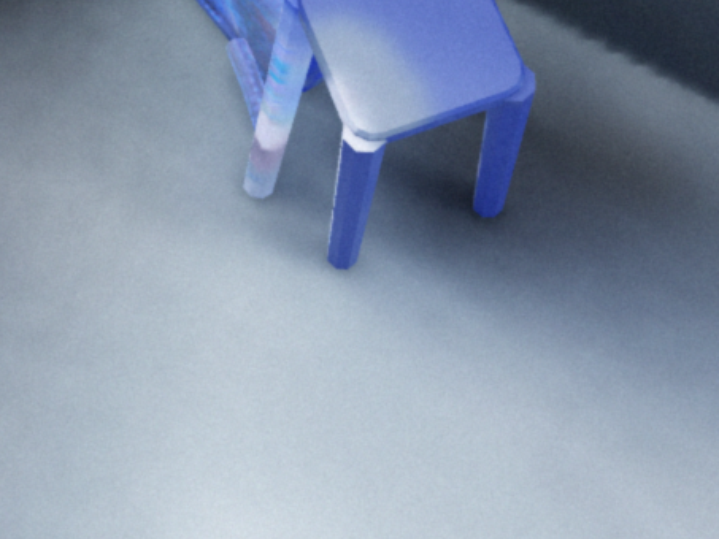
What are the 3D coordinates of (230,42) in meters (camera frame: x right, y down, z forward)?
(-0.202, -0.359, 2.700)

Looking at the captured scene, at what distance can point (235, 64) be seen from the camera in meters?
2.686

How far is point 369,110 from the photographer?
7.376 feet

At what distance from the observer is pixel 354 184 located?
7.700 feet

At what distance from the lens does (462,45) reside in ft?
7.501

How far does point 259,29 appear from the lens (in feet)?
8.725

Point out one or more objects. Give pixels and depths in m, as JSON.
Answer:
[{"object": "blue stool", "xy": [405, 40], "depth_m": 2.284}]

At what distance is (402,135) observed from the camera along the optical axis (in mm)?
2259

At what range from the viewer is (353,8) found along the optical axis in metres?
2.294

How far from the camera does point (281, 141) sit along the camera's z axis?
256.1 cm

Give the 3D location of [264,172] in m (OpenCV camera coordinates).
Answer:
(-0.145, -0.149, 2.621)
